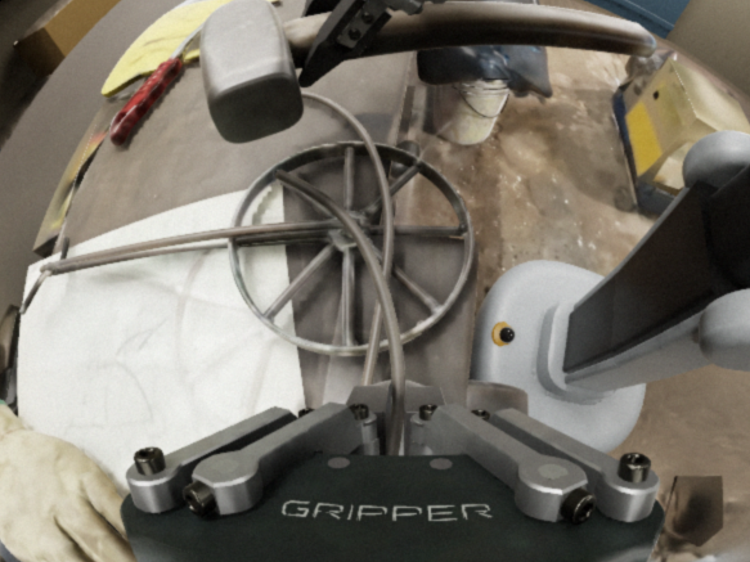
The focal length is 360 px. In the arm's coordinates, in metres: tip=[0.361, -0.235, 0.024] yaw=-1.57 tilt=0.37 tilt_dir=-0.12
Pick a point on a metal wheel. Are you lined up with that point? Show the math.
Metal wheel: at (245, 237)
Where the gripper would land: (396, 389)
Error right in the image ~ -0.100 m
Error up in the image ~ 0.093 m
Image right, in the arm's axes = (cos(yaw), sin(yaw)) = (cos(-1.57), sin(-1.57)) = (0.001, -1.000)
Image up, in the arm's axes = (-sin(yaw), cos(yaw)) = (1.000, 0.001)
Move = error right * image right + error up * image up = -0.100 * (0.001, -1.000) + 0.093 * (1.000, 0.001) = (0.093, 0.100) m
New position = tip + move = (0.361, -0.235) + (0.093, 0.100) = (0.454, -0.135) m
Length of the move = sqrt(0.093**2 + 0.100**2) = 0.137 m
Lined up (within 0.02 m)? 0.137 >= 0.02, so no
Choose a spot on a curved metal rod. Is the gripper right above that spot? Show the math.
Curved metal rod: at (384, 190)
Where the gripper would land: (396, 389)
Error right in the image ~ -0.010 m
Error up in the image ~ 0.124 m
Image right, in the arm's axes = (cos(yaw), sin(yaw)) = (cos(-1.57), sin(-1.57)) = (0.001, -1.000)
Image up, in the arm's axes = (-sin(yaw), cos(yaw)) = (1.000, 0.001)
Move = error right * image right + error up * image up = -0.010 * (0.001, -1.000) + 0.124 * (1.000, 0.001) = (0.124, 0.010) m
New position = tip + move = (0.361, -0.235) + (0.124, 0.010) = (0.485, -0.225) m
Length of the move = sqrt(0.124**2 + 0.010**2) = 0.124 m
Lined up (within 0.02 m)? 0.124 >= 0.02, so no
